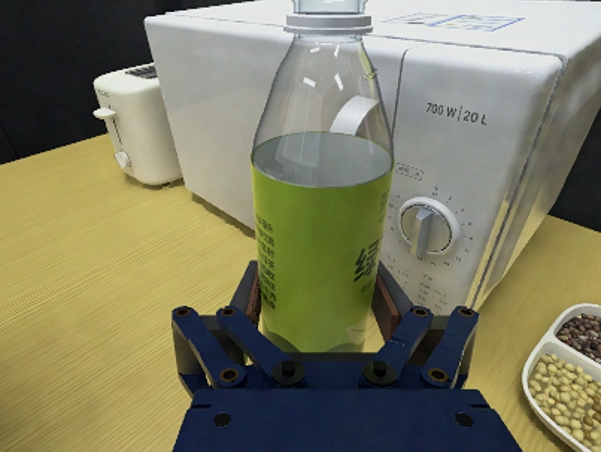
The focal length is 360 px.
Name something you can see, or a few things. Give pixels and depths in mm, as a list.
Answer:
- clear bottle [324, 193]: 132 mm

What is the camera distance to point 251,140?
372 mm

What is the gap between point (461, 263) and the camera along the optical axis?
0.858 feet

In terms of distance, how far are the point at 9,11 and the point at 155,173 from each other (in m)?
0.70

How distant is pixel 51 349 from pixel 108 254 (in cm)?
14.2

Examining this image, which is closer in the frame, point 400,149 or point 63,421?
point 400,149

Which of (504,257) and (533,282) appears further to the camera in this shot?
(533,282)

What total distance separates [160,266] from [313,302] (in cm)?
32.8

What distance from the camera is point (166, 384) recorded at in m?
0.31

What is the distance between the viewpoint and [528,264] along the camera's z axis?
427mm

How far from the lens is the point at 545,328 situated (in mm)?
355

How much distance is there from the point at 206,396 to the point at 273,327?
0.09 meters

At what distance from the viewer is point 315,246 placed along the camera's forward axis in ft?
0.48

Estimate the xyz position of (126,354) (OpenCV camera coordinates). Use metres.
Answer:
(-0.168, 0.123, 0.339)

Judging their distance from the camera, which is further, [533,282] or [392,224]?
[533,282]

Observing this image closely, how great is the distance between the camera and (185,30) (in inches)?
14.31

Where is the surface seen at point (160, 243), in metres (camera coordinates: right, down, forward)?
(-0.188, 0.024, 0.473)

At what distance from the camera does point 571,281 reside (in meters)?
0.41
